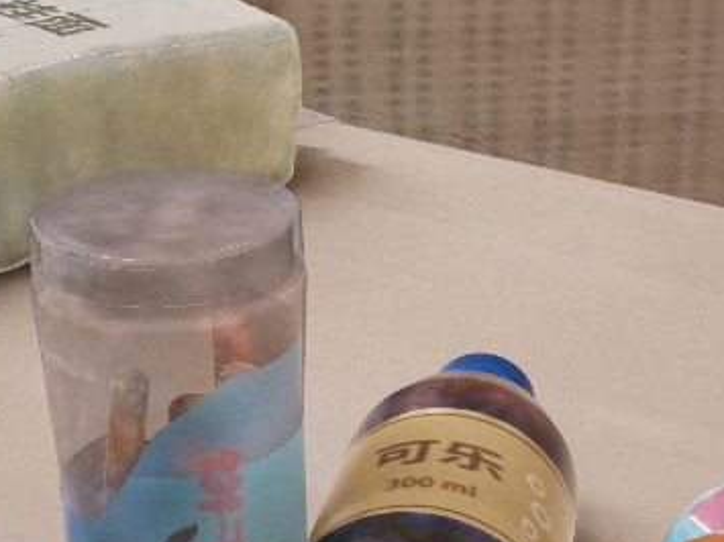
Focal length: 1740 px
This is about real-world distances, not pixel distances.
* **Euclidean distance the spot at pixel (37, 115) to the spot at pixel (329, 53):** 85.8 cm.
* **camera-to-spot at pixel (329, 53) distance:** 145.3 cm.
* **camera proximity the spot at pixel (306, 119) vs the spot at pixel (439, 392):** The spot at pixel (439, 392).
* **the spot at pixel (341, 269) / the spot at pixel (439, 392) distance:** 22.5 cm.
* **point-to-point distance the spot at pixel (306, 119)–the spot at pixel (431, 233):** 8.9 cm.
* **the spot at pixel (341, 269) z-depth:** 62.5 cm.
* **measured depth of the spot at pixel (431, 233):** 65.8 cm.
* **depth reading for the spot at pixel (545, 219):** 67.1 cm.
